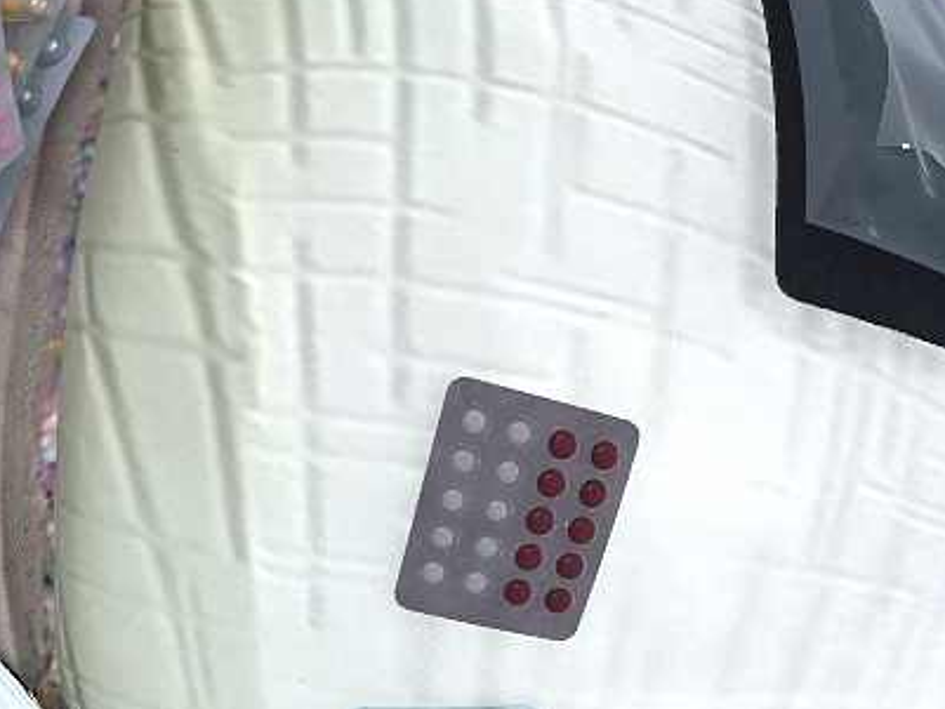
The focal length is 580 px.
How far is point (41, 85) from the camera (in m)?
0.124
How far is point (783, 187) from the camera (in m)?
0.124
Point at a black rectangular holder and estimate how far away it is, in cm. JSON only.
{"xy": [913, 194], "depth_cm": 10.2}
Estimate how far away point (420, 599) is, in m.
0.149
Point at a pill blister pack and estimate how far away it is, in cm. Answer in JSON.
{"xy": [550, 467], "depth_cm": 14.4}
